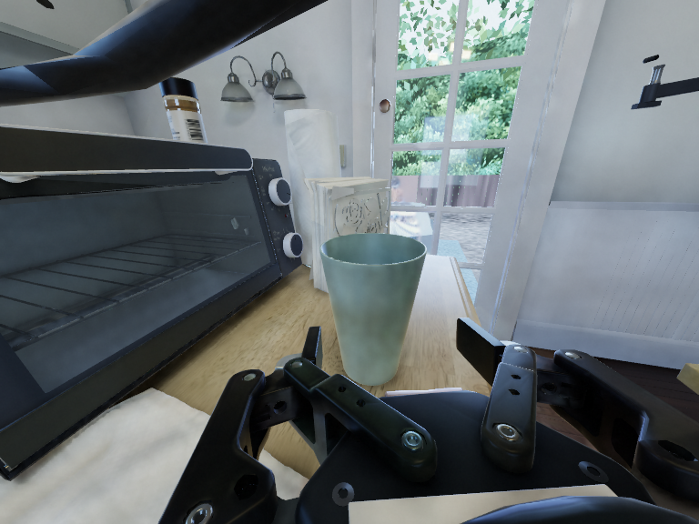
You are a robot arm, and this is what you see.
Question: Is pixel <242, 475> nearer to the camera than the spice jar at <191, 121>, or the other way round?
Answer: pixel <242, 475>

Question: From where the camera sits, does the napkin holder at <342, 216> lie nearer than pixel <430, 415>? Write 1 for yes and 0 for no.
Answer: 0

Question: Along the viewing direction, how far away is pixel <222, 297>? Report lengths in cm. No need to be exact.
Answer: approximately 28 cm

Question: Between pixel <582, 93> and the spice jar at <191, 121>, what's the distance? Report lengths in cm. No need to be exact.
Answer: approximately 160 cm

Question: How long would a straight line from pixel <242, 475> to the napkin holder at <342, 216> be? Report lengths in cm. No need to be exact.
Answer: approximately 32 cm

